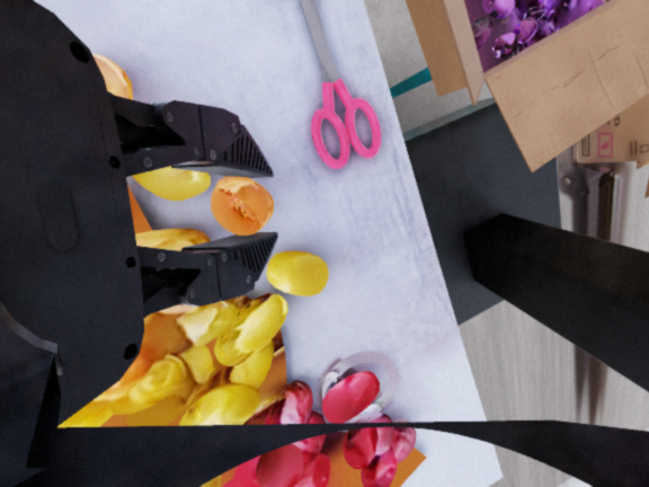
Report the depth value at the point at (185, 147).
119 mm
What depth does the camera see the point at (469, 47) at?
333 mm
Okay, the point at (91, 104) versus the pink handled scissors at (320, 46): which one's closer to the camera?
The point at (91, 104)
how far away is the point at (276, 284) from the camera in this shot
235 mm
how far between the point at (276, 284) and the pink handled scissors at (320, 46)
188 mm
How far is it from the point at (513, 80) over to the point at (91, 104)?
521 mm
